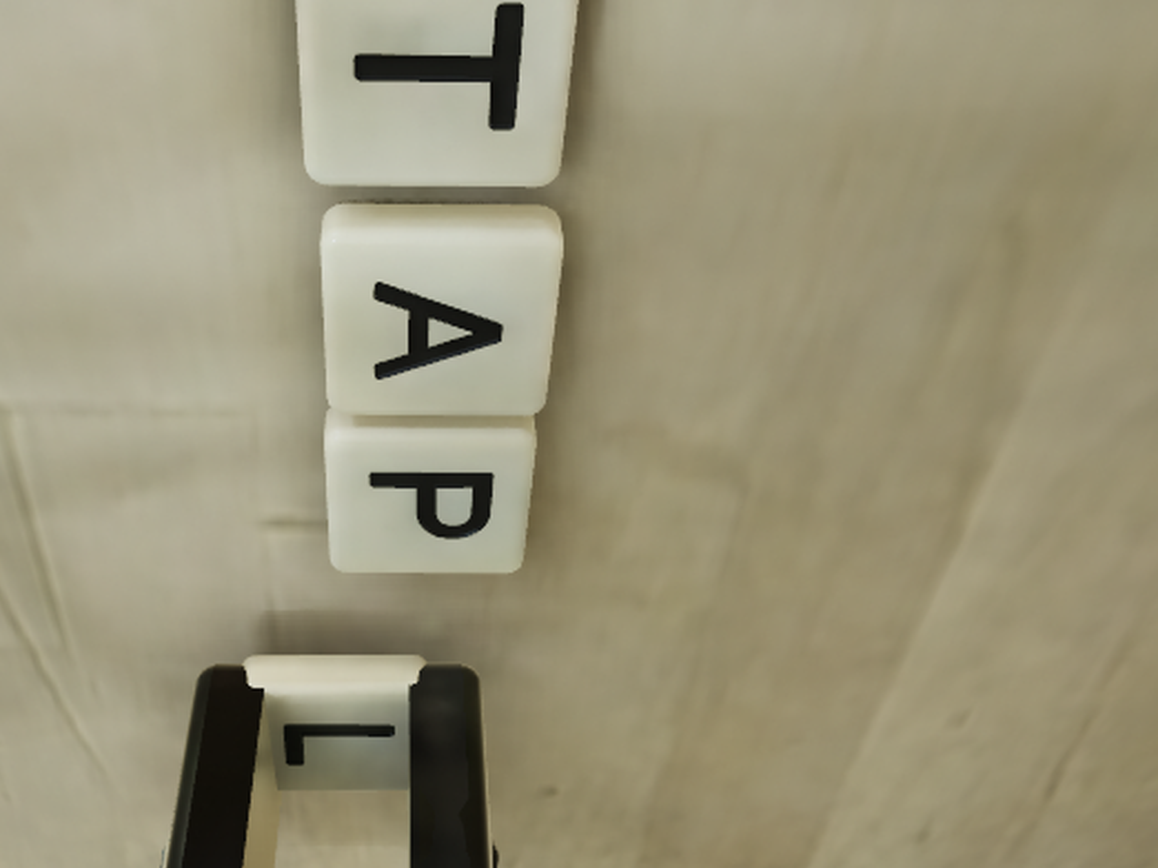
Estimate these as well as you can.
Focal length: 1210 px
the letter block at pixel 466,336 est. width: 0.7 inches.
